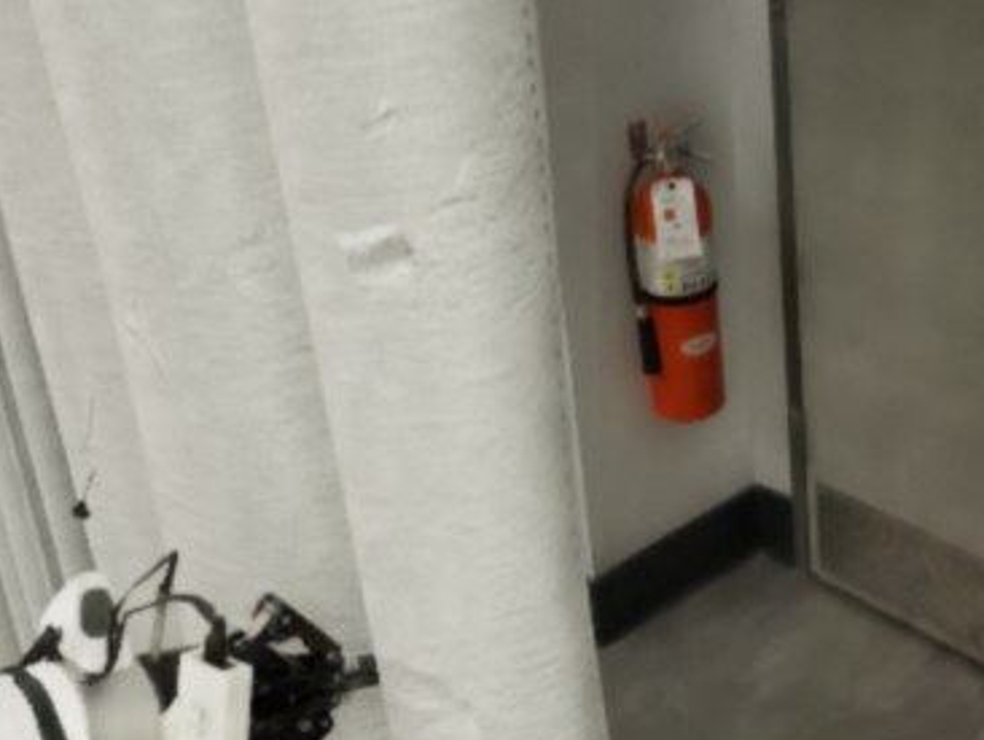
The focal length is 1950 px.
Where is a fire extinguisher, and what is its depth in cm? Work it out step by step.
Location: (678, 324)
Opposite edges: (629, 273), (714, 267)
Apparent size = √((714 − 629)² + (273 − 267)²) = 85 px
Actual size ≈ 13.8 cm
Distance from the camera = focal length × actual size / apparent size = 1950 × 13.8 / 85 = 316.6 cm
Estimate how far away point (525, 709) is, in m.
1.213
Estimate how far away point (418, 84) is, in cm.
102.4
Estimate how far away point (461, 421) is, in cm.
111.4
